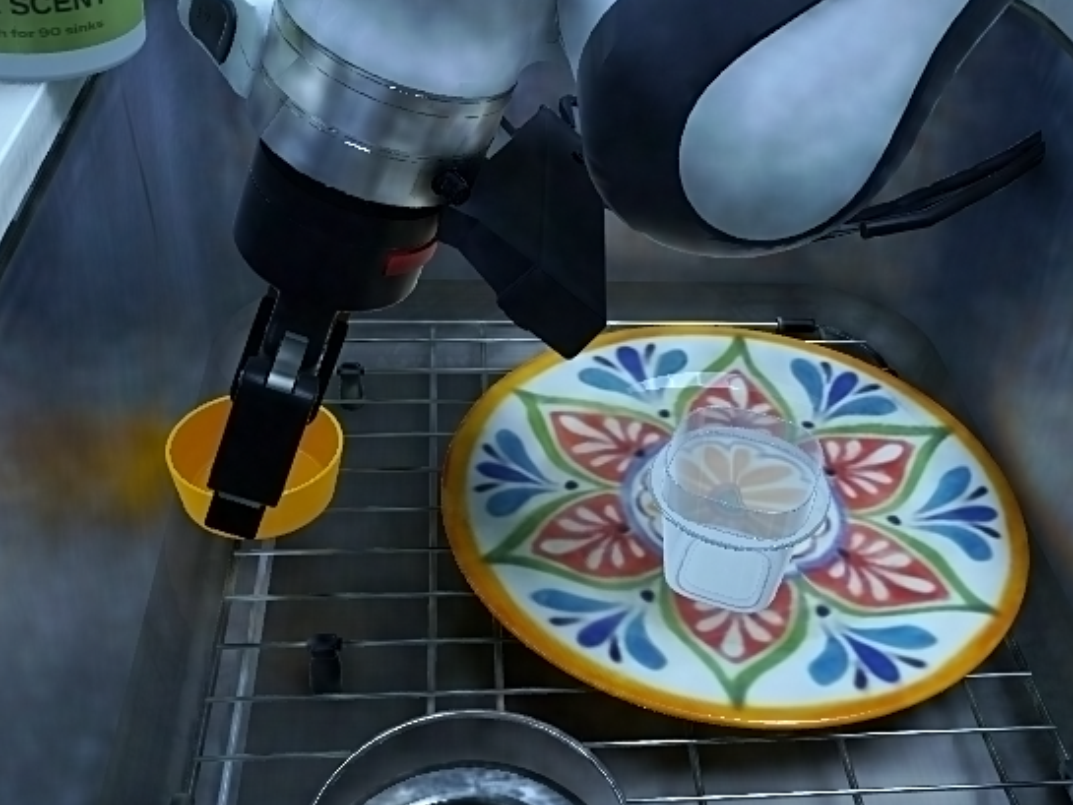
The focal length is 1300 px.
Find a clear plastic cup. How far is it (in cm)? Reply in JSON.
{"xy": [703, 485], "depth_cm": 57.5}
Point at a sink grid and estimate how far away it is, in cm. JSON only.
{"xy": [351, 382], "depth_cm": 67.8}
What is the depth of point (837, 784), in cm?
52.1
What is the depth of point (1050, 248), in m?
0.596
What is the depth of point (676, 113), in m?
0.356
